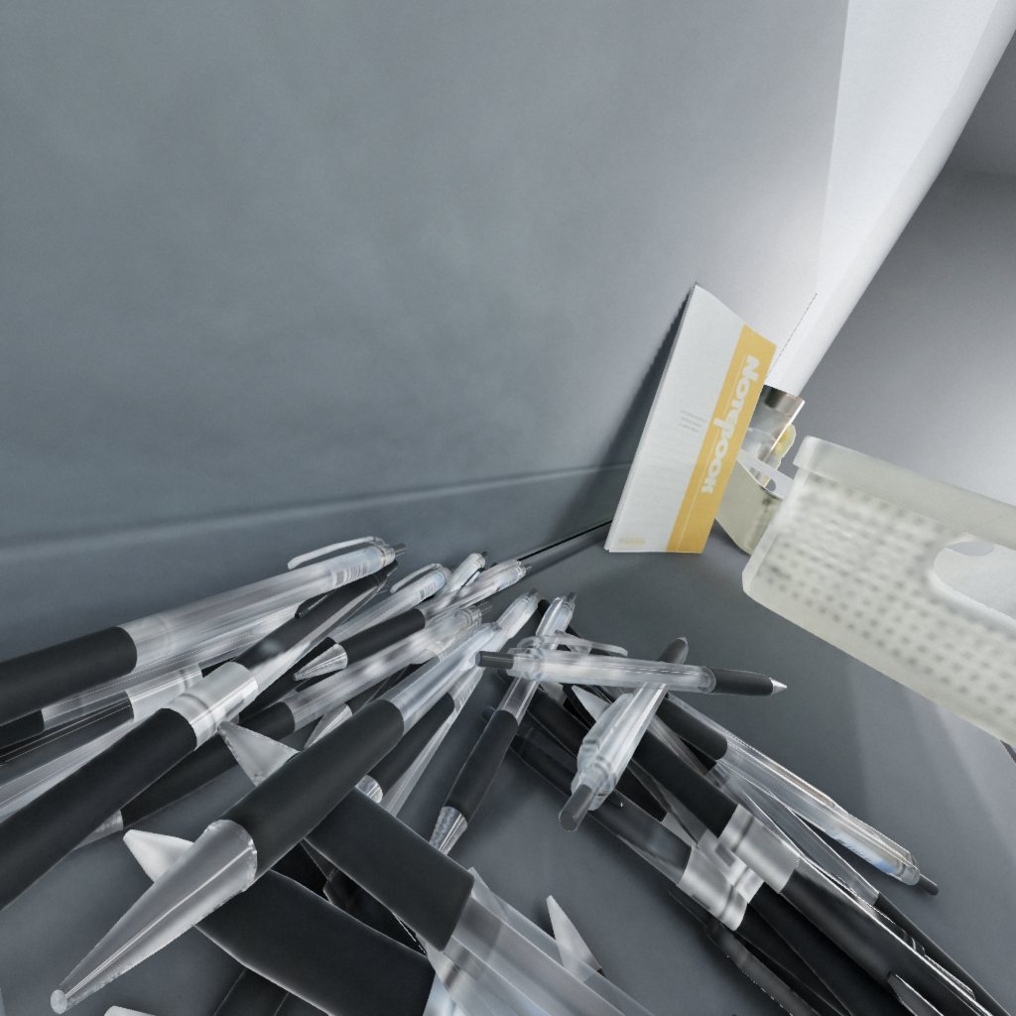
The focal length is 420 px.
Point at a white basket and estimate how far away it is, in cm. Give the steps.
Position in the image: (886, 548)
Edge pixels: (874, 668), (958, 486)
Apparent span = √((958 - 874)² + (668 - 486)²) = 200 px
True span ≈ 7.6 cm
Distance = focal length · true span / apparent span = 420 · 7.6 / 200 = 16.0 cm
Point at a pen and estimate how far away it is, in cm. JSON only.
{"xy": [243, 676], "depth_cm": 9.5}
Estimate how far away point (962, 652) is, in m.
0.15
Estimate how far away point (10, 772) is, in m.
0.08
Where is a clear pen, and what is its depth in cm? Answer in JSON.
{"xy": [358, 843], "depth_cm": 6.3}
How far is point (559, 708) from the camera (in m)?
0.16
